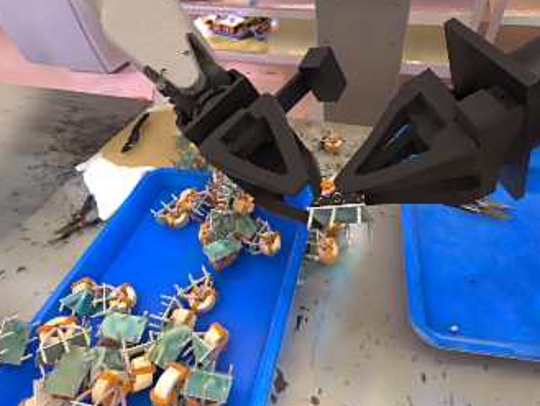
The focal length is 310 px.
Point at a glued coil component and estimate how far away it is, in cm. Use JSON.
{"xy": [330, 199], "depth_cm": 19.0}
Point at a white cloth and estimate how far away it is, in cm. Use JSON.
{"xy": [114, 183], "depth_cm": 44.8}
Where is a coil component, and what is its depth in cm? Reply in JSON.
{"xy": [7, 344], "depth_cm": 27.6}
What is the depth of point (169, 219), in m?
0.398
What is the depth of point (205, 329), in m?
0.317
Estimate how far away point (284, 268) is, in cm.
35.6
